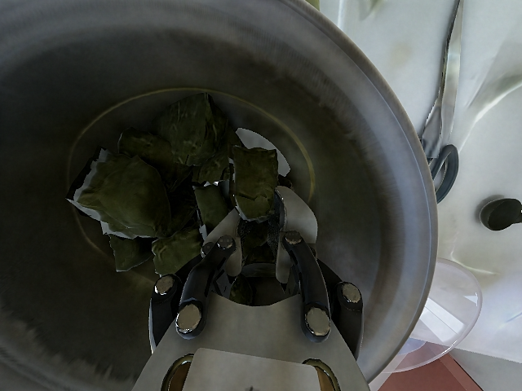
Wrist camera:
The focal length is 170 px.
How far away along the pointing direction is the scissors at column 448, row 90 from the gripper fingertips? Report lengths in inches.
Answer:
The scissors are 3.7 inches ahead.
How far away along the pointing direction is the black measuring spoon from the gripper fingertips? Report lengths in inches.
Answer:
The black measuring spoon is 1.9 inches ahead.
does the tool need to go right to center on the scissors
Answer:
yes
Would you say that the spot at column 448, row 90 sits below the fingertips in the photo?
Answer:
No.
